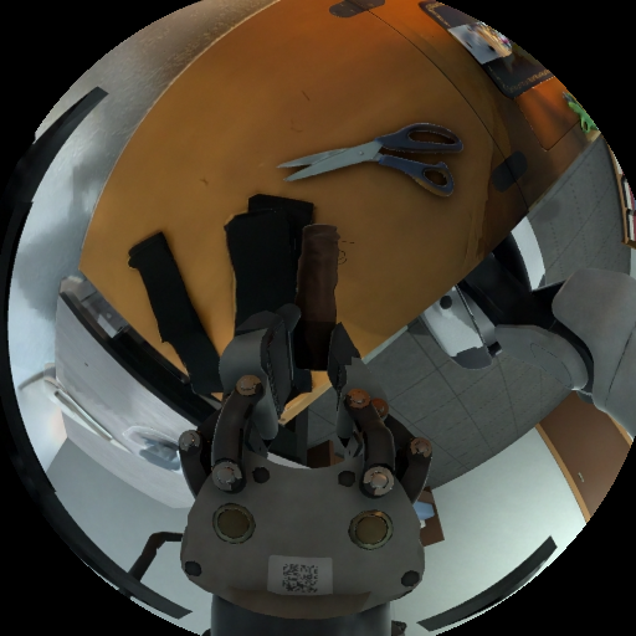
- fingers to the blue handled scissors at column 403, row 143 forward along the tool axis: 6 inches
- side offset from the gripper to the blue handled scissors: right 3 inches
